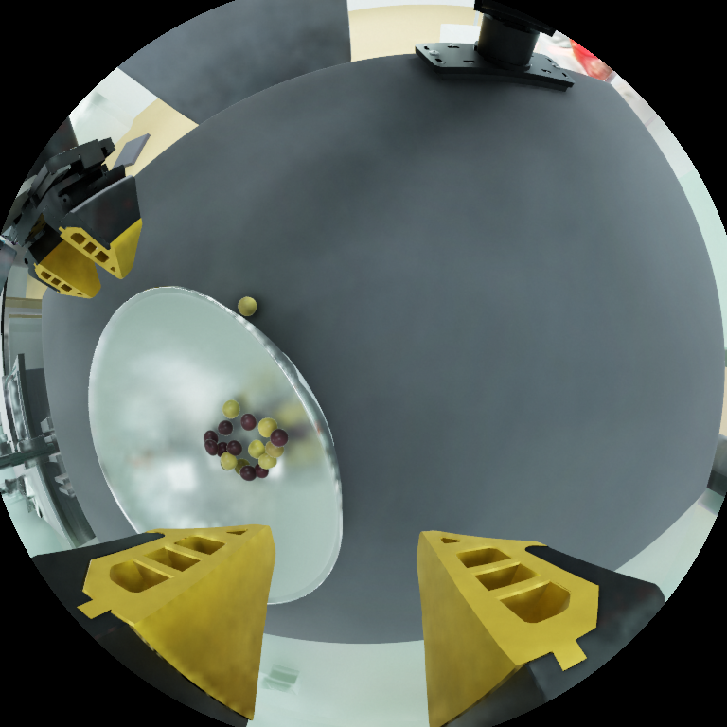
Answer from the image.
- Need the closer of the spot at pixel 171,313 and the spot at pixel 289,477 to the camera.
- the spot at pixel 171,313
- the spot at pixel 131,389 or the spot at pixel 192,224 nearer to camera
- the spot at pixel 131,389
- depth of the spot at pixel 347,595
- approx. 207 millimetres
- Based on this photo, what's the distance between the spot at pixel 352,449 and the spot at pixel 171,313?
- approx. 161 millimetres
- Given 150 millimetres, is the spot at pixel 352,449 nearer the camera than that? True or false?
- false
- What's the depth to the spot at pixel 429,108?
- approx. 164 millimetres
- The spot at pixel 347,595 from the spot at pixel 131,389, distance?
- approx. 290 millimetres
